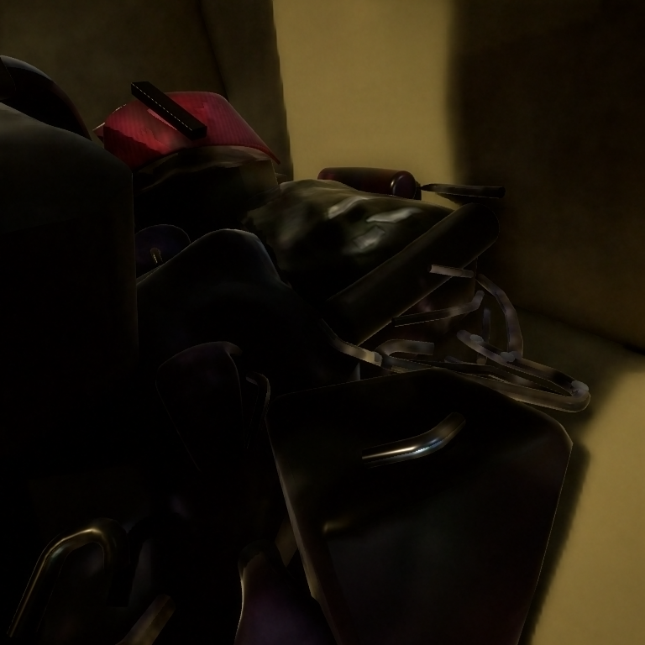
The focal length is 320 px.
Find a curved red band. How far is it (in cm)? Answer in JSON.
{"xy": [150, 124], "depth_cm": 10.1}
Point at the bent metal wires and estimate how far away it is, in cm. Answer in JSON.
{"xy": [550, 396], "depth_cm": 5.4}
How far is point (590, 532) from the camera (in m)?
0.055
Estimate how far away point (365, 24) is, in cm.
11.2
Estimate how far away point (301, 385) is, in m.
0.060
